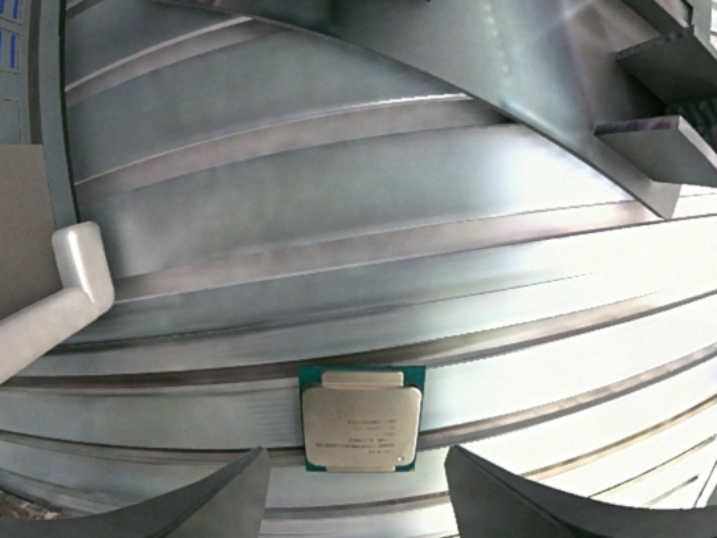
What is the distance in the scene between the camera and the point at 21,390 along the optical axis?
0.135 metres

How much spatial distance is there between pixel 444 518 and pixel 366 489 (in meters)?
0.047

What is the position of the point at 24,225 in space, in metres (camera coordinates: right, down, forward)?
(-0.102, -0.014, 0.081)

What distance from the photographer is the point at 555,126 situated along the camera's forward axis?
104mm

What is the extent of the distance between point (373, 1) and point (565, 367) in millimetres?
149

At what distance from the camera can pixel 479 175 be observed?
4.42 inches

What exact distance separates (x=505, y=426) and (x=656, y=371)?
0.091 metres

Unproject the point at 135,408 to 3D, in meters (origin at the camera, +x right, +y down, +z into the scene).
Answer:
(-0.097, 0.061, 0.133)

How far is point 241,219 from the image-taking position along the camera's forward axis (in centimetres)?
11.5

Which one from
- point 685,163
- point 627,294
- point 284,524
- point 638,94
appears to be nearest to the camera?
point 685,163

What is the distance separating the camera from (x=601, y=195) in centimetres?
11.4

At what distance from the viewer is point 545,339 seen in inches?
5.09

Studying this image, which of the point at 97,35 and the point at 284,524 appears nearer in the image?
the point at 97,35

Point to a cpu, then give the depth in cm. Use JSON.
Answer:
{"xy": [355, 431], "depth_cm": 12.9}

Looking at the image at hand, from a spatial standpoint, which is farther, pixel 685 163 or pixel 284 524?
pixel 284 524

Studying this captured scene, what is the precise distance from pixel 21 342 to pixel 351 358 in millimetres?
110

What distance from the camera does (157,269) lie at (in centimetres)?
11.9

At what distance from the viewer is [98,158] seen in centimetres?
10.8
